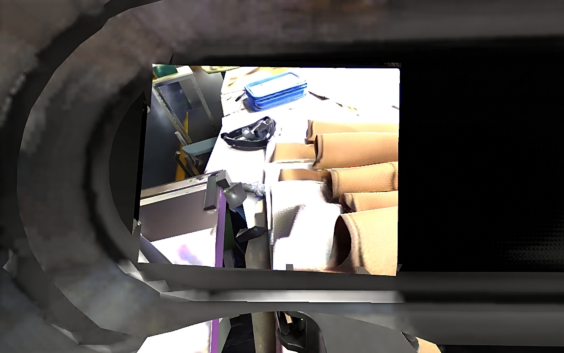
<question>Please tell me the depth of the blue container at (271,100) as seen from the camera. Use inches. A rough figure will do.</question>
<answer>Estimated at 33 in.</answer>
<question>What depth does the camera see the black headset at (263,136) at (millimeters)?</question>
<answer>The depth is 574 mm.</answer>
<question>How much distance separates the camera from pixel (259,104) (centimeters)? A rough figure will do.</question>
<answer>Approximately 83 cm.</answer>
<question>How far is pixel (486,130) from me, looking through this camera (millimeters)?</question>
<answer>It's about 15 mm away.</answer>
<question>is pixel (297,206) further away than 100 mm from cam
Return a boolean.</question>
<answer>true</answer>
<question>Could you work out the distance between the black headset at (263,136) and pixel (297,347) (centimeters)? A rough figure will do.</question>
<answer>I'd say 53 cm.</answer>
